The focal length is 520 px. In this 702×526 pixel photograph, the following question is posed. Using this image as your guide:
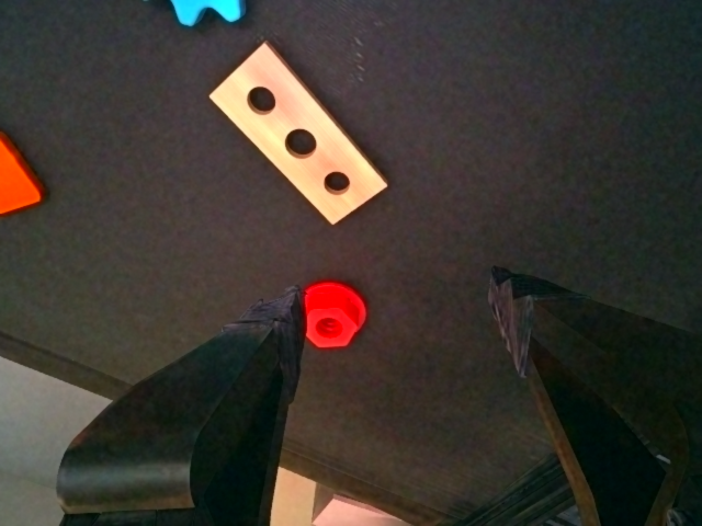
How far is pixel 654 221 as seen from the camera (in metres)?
0.219

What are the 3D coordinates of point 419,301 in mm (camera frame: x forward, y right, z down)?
(249, 33, 19)

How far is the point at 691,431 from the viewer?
0.228ft

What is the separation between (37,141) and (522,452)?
0.984 ft

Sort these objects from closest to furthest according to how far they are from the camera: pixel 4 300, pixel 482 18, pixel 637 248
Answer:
1. pixel 482 18
2. pixel 637 248
3. pixel 4 300

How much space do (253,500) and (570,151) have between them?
170 millimetres

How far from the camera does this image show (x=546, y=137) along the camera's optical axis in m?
0.200

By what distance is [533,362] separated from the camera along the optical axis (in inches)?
4.86

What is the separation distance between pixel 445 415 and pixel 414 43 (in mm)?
202

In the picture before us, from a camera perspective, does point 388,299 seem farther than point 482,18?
Yes

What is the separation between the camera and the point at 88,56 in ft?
0.623

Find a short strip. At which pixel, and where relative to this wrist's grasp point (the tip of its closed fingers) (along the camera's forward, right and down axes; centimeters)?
[304, 115], offset (4.6, -3.1, -6.2)

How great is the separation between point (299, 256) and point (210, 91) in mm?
80

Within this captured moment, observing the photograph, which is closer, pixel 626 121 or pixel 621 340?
pixel 621 340

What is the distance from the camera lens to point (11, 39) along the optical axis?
188 mm

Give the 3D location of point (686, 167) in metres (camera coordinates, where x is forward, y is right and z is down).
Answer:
(0.204, 0.132, -0.038)

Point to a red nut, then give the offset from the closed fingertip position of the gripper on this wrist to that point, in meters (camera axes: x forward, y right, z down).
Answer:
(344, 298), offset (0.095, -0.016, 0.010)

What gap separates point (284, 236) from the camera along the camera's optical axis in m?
0.231

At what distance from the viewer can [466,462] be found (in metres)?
0.319
